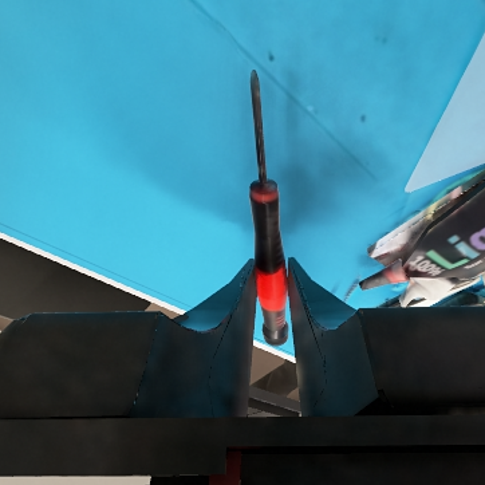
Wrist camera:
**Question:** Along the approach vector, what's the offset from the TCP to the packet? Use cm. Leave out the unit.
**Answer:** 1.5

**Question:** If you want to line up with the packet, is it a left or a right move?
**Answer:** right

